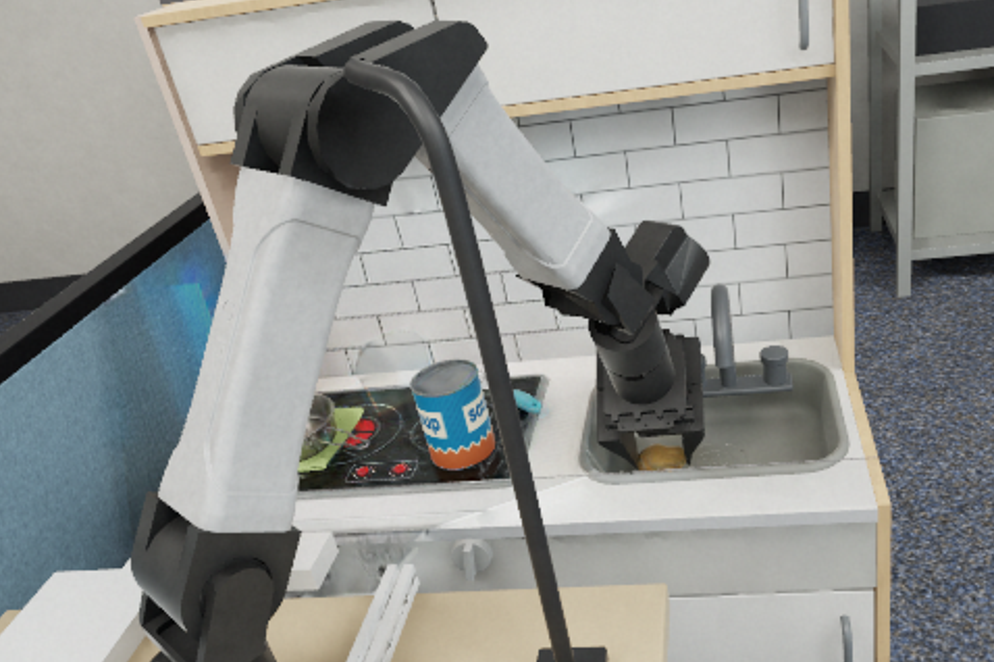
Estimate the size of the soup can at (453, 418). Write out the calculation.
Actual span ~ 10.3 cm
Opposite edges: (440, 362), (465, 468)
Span in pixels = sqrt((465 - 440)**2 + (468 - 362)**2) = 109 px
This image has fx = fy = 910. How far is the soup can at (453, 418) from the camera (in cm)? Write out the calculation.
Distance from the camera = focal length * actual span / span in pixels = 910 * 10.3 / 109 = 86.0 cm
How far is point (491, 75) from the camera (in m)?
0.80
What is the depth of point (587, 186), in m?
0.92
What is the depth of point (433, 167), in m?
0.40
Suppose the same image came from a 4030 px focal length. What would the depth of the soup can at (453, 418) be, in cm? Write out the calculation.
Distance from the camera = focal length * actual span / span in pixels = 4030 * 10.3 / 109 = 380.8 cm
